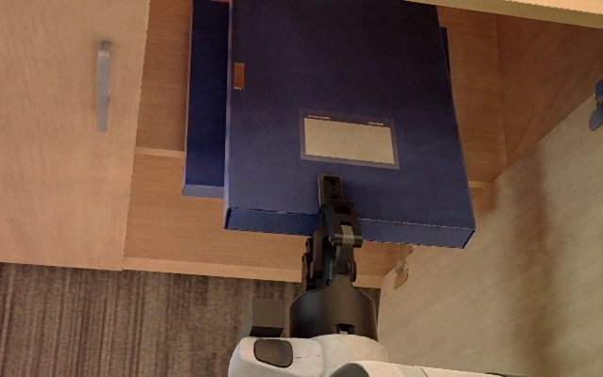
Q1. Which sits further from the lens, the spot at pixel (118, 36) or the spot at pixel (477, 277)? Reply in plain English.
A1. The farther one is the spot at pixel (477, 277).

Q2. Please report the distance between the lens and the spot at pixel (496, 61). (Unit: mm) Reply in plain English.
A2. The depth is 1123 millimeters.

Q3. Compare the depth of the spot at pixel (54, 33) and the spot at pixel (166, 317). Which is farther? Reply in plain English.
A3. I'd go with the spot at pixel (166, 317).

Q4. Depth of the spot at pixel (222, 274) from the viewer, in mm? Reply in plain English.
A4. 1432 millimeters, roughly.

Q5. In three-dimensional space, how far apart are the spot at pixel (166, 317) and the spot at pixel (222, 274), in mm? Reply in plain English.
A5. Around 114 millimeters.

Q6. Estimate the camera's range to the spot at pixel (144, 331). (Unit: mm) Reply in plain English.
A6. That's 1383 millimeters.

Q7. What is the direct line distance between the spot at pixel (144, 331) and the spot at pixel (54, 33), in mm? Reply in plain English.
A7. Somewhere around 765 millimeters.

